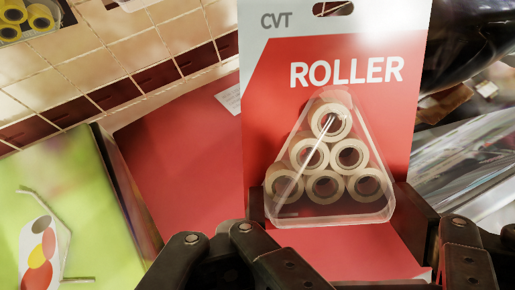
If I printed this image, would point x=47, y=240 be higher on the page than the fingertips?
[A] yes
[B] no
B
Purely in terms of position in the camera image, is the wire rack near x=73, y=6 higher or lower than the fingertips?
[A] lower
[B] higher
B
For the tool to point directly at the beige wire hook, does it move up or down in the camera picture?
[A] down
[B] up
A
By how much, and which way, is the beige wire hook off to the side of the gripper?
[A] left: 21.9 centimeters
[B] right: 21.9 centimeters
A
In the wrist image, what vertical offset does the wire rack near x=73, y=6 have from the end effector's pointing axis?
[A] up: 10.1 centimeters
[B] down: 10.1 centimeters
A
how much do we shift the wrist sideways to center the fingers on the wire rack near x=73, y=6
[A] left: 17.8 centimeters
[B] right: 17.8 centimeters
A
